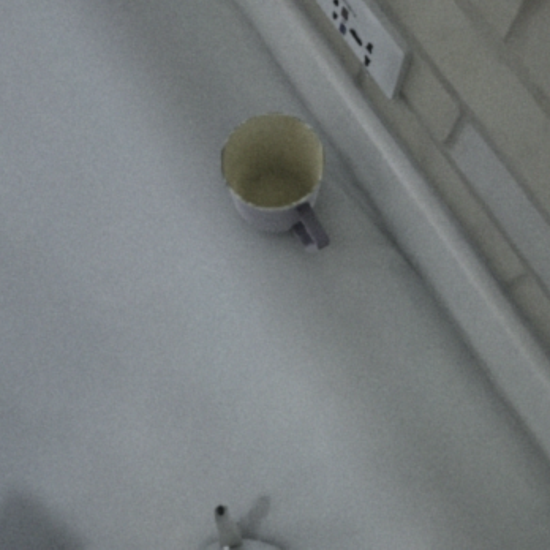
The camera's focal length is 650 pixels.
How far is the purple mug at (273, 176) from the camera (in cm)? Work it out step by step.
True span ≈ 11.0 cm
Opposite edges: (270, 112), (276, 230)
Span in pixels = √((276 − 270)² + (230 − 112)²) = 118 px
Distance = focal length × true span ÷ span in pixels = 650 × 11.0 ÷ 118 = 60.6 cm
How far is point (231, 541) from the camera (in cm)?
53.5
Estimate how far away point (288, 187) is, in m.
0.654
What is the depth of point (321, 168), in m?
0.567
